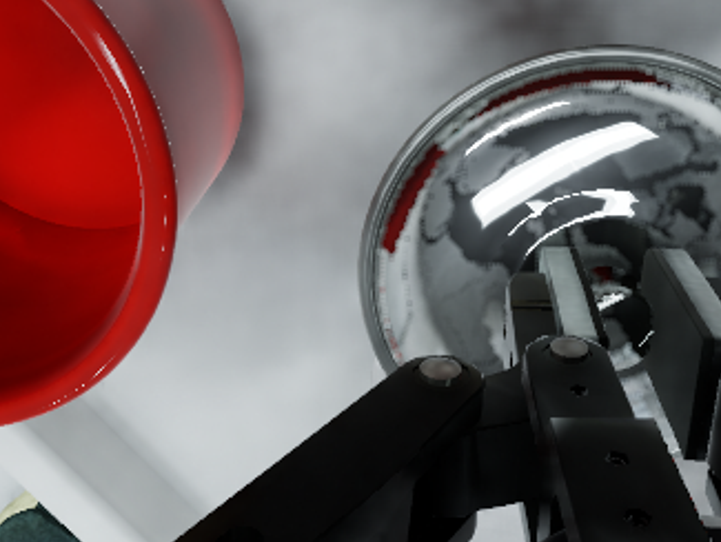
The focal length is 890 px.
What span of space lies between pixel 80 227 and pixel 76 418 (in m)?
0.05

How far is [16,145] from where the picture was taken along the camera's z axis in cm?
22.0

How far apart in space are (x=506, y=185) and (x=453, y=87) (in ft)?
0.17

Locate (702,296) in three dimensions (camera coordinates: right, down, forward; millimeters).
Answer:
(55, 4, 142)

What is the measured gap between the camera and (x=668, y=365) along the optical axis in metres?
0.15

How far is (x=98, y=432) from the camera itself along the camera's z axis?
24.7 cm

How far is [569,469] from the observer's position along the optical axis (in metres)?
0.09

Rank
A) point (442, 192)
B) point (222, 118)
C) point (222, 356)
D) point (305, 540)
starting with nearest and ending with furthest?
1. point (305, 540)
2. point (442, 192)
3. point (222, 118)
4. point (222, 356)

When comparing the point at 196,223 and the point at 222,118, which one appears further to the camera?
the point at 196,223

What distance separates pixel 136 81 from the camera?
0.433ft

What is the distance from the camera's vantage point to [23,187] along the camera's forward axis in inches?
8.86

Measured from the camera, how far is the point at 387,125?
0.21m

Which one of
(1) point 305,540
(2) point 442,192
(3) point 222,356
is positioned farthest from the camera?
(3) point 222,356

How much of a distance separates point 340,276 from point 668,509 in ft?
0.49

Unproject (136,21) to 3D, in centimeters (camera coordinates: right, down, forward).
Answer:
(-3.8, -4.2, 15.2)

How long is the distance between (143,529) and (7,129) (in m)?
0.11

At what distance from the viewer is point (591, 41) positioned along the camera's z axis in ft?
0.65

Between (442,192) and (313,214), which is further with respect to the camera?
(313,214)

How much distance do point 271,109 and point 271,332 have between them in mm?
60

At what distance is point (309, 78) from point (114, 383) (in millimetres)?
102

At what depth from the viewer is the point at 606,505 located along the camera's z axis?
3.42 inches

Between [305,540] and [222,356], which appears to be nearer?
[305,540]

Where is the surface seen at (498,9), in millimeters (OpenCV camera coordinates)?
(31, -59, 197)
